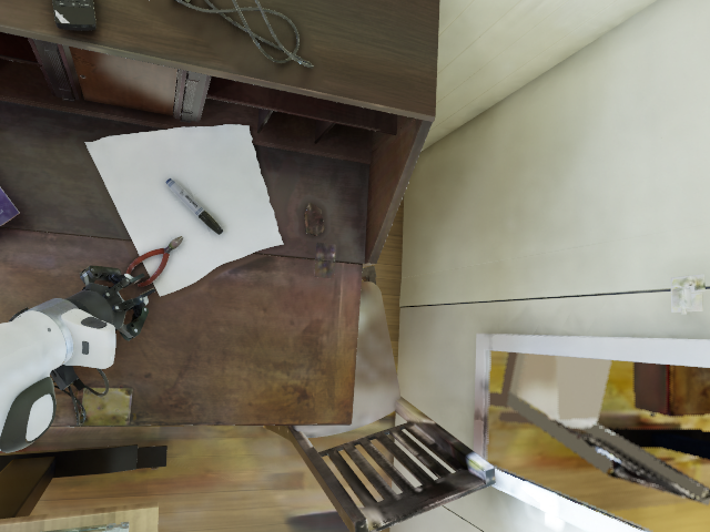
Determine the distance from the spot at (553,531) to the white paper sheet at (234,174). In cm, please.
Answer:
102.2
Need the farther of the chair at (456,454) and the cable at (200,9) from the camera.
Answer:
chair
Which of these two is further from the camera: the spot at (51,213), the spot at (533,21)?
Answer:
spot at (533,21)
Is it the spot at (192,362) or the spot at (263,473) that's farther from the camera?
Answer:
spot at (263,473)
Pick the nearer of the spot at (553,531) and the spot at (153,353).
Answer:
spot at (153,353)
Measure how far the chair at (456,454) and the spot at (192,362) are from each other. In cm, please.
Answer:
61.7
checking depth order, the spot at (445,442) or the white paper sheet at (234,174) nearer the camera?
Answer:
white paper sheet at (234,174)
